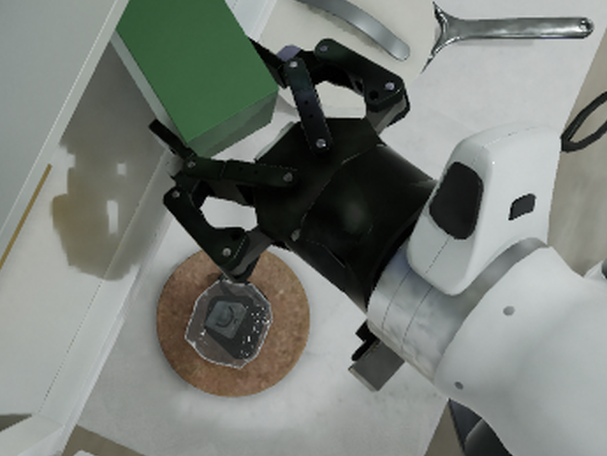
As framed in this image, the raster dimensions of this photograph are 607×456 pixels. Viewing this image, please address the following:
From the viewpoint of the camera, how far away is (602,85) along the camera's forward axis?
221.2cm

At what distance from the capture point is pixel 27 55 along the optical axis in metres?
0.371

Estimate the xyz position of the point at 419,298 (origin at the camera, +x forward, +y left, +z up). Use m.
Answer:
(0.430, -0.053, -0.032)

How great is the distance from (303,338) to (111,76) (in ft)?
1.930

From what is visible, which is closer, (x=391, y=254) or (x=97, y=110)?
(x=391, y=254)

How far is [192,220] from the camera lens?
503mm

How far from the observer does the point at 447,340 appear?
1.388ft

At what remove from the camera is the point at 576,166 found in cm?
218.9

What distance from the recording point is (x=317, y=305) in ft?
3.832

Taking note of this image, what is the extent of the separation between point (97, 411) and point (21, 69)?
32.59 inches

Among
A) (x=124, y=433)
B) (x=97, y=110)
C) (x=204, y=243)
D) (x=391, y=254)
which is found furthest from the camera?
(x=124, y=433)

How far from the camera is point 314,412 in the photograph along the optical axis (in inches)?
45.50

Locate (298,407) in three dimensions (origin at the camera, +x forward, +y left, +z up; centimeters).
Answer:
(115.5, 0.6, -21.8)

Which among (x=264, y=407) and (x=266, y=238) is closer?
(x=266, y=238)

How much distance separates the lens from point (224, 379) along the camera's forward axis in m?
1.141

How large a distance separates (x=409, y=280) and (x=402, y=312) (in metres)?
0.015

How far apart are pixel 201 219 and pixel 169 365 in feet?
2.223
